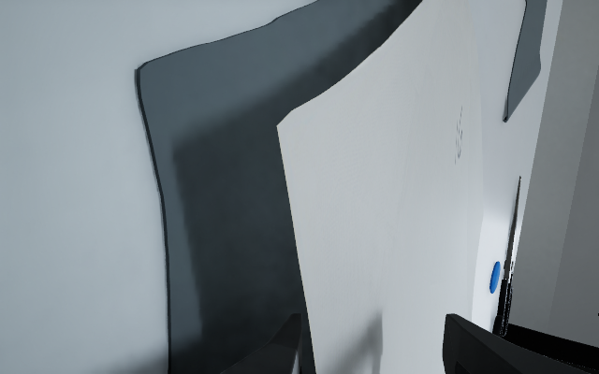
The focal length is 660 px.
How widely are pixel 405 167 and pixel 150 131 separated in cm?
10.8

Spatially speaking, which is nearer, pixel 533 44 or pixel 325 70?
pixel 325 70

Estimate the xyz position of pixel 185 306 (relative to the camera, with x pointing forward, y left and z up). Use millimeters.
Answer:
(159, 27, -29)

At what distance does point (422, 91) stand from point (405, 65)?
0.101ft

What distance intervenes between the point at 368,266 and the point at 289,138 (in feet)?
0.23

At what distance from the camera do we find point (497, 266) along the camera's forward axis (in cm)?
65.2

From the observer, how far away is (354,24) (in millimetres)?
221

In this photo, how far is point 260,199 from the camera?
7.23 inches

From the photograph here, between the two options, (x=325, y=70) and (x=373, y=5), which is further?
(x=373, y=5)

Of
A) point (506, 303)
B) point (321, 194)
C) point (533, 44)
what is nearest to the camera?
point (321, 194)

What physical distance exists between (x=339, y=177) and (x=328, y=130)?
14mm

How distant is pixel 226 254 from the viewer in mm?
172

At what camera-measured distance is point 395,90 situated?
0.20 m

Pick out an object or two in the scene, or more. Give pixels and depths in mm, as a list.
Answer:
- black handled scissors (505, 292): 736 mm

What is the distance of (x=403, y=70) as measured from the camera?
206 mm

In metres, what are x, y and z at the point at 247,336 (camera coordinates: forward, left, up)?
(0.192, 0.015, -0.043)

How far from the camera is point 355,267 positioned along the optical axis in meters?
0.17

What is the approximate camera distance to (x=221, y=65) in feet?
0.51
